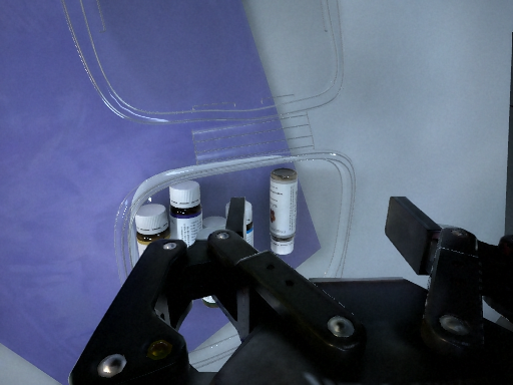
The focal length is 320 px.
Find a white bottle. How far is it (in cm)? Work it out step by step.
Position in the image: (288, 184)
Opposite edges: (282, 240), (284, 168)
Size in pixels = sqrt((284 - 282)^2 + (240 - 168)^2) = 72 px
Actual size ≈ 6.5 cm
Depth = focal length * actual size / size in pixels = 320 * 6.5 / 72 = 28.9 cm
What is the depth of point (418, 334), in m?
0.077
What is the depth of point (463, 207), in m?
0.521
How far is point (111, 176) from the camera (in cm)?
21.8
